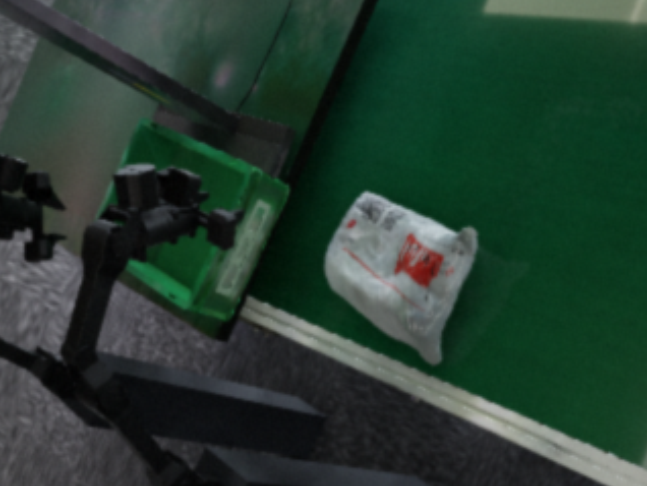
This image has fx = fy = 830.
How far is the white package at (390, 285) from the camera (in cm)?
150.8
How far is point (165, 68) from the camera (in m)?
2.00
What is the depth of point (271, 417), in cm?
231.7
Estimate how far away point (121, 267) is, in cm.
128.7
